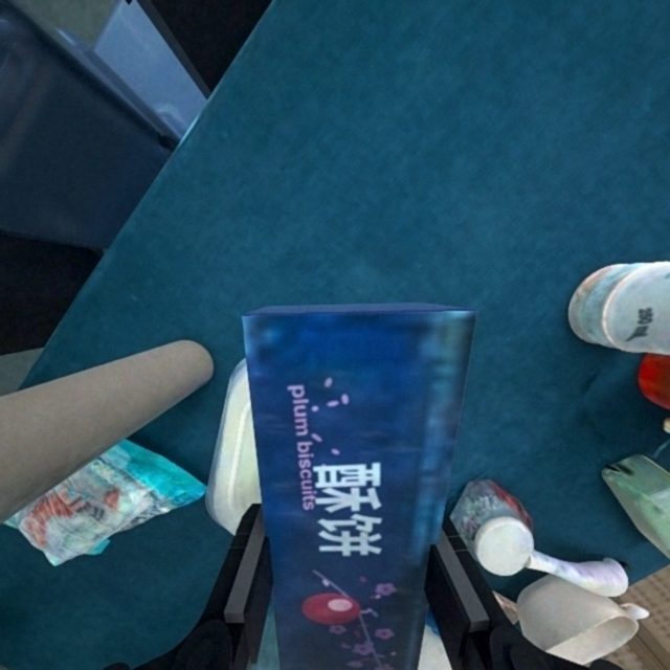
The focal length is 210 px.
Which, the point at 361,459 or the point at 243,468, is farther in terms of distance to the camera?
the point at 243,468

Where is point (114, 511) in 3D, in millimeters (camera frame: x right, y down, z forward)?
(-231, 185, 218)

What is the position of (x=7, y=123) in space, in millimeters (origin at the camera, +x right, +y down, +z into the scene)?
(-288, -187, 183)

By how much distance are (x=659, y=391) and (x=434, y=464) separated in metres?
0.304

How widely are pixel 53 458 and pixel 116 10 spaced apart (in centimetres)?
85.6

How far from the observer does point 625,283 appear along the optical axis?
0.540ft

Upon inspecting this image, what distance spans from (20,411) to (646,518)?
49.4cm

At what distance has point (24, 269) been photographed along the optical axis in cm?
30.1

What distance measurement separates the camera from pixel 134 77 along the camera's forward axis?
44.9 cm

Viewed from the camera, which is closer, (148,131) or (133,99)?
(148,131)

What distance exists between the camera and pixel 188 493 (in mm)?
246

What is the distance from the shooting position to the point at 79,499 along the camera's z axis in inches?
8.46

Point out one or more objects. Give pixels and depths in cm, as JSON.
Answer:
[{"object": "stacked cups", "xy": [576, 299], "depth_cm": 19.2}, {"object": "cup", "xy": [598, 292], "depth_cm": 17.8}, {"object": "dark blue box", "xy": [334, 429], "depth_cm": 5.9}, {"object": "drink bottle", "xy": [97, 406], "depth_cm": 11.8}]

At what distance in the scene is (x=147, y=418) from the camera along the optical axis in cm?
14.8

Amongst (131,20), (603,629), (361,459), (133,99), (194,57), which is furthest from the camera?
(131,20)

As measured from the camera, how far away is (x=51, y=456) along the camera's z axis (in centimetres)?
9.7

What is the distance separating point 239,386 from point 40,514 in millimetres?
310

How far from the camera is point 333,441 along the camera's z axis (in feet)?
0.198
